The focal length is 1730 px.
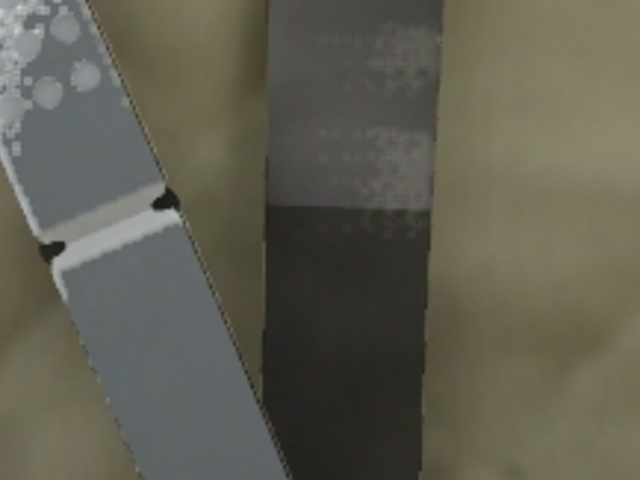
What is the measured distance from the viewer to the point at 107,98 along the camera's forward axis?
0.123 metres

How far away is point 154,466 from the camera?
0.411 feet

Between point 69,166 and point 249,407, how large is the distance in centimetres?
2.2

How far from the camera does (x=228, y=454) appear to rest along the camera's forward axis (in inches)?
4.91

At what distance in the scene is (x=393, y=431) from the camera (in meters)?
0.130

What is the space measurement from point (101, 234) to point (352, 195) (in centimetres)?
1.9

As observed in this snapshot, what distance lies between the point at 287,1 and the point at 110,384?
31 millimetres

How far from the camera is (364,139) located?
0.419 ft

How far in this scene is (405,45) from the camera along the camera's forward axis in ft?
0.416

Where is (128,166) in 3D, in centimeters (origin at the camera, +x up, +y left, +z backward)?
(0.5, 1.4, -12.4)

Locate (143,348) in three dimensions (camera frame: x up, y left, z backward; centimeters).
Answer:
(-0.8, 1.3, -12.5)

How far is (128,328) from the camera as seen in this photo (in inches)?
4.91

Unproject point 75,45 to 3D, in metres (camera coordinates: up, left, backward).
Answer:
(0.014, 0.017, -0.123)

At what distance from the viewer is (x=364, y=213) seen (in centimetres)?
12.8

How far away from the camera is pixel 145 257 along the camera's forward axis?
0.408 ft
